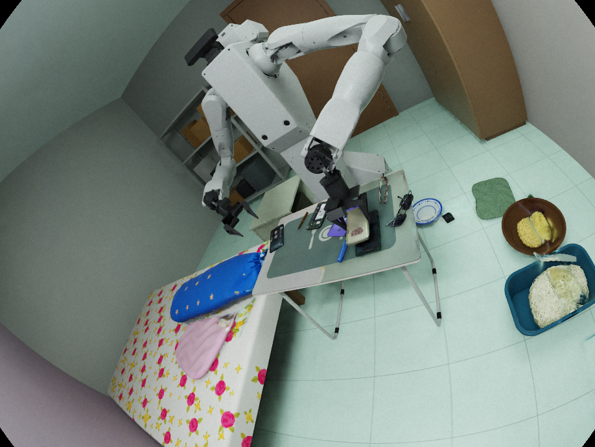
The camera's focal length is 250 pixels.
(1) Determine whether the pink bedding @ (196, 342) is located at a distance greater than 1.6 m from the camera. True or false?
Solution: False
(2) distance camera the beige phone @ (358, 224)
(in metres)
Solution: 0.679
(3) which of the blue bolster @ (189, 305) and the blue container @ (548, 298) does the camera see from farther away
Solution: blue bolster
